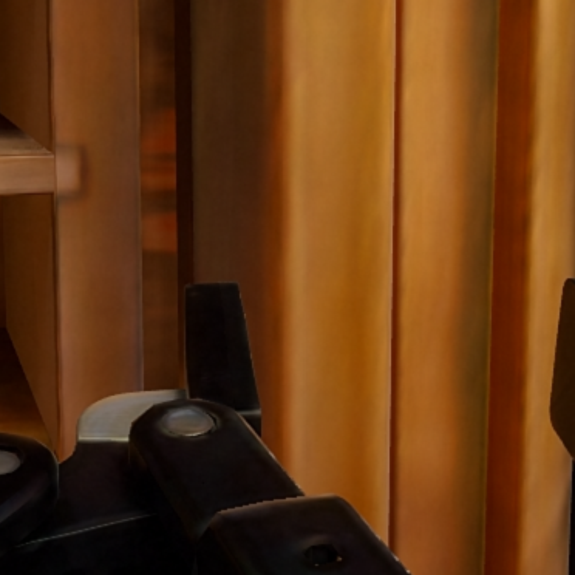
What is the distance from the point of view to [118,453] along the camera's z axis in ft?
0.41

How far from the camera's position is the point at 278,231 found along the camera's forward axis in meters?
0.21

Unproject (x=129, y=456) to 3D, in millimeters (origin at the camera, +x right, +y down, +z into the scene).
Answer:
(-15, 16, 121)

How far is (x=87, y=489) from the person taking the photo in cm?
11.9

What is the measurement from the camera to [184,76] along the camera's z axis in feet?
1.17

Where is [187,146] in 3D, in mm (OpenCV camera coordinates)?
(-28, -40, 360)

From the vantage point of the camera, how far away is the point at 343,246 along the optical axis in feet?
0.70

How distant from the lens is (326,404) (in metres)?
0.22

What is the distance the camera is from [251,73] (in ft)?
0.72

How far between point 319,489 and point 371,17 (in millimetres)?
80

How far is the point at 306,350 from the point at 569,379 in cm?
5.9

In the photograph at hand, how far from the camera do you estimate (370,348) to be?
0.22 metres

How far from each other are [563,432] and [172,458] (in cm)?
7.2

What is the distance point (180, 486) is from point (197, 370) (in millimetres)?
30

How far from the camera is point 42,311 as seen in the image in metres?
0.29

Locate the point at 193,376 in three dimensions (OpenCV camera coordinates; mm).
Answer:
(-10, 10, 136)
